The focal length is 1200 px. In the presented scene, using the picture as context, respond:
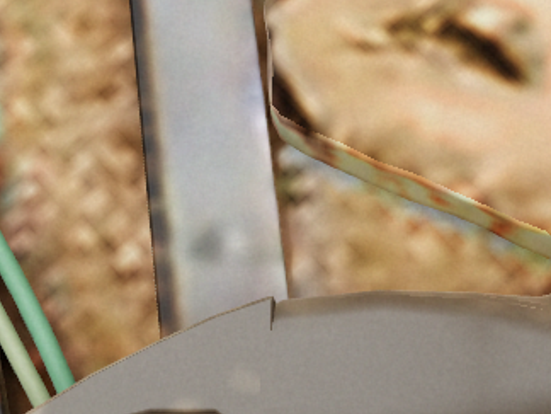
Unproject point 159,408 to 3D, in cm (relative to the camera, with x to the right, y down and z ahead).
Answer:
(-1.4, 2.3, 14.4)

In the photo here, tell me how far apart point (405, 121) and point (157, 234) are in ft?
0.13

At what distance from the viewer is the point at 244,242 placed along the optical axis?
17.4 cm

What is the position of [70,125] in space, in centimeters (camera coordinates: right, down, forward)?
(-3.1, -1.3, 18.7)

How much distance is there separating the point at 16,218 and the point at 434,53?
0.07 m

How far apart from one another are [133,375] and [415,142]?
0.05 m

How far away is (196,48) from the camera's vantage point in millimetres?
182

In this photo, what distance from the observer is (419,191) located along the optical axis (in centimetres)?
17.2

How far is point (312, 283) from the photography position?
176 mm

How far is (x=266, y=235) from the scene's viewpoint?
0.17m

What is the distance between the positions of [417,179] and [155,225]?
0.04m

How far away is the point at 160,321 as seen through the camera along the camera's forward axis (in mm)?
173

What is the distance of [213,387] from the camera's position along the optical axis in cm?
14.4

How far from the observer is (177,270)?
174mm
